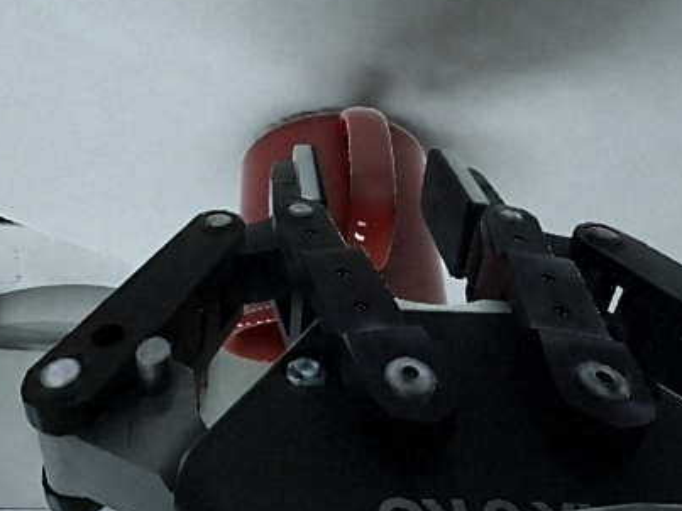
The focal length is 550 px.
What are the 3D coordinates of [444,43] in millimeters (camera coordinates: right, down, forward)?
(32, -70, 179)

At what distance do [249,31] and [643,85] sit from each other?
0.468 ft

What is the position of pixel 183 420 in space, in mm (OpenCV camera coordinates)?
(-24, 24, 82)

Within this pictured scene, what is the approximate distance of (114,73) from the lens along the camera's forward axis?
0.592ft

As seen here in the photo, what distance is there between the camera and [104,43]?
0.166 metres

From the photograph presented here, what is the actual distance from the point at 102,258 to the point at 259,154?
0.725 metres

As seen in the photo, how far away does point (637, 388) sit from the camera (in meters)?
0.081

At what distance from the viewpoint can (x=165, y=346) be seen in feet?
0.275

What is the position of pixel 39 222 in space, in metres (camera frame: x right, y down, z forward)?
(-0.171, -0.019, 0.290)

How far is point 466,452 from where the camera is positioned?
0.256 ft

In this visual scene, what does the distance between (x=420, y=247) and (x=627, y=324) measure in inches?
3.27

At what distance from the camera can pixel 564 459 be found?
0.080 metres

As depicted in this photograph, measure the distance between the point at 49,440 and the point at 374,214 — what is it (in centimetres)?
10.3

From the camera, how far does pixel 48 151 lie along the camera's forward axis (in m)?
0.224

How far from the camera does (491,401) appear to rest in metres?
0.087

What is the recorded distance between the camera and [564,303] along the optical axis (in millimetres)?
98
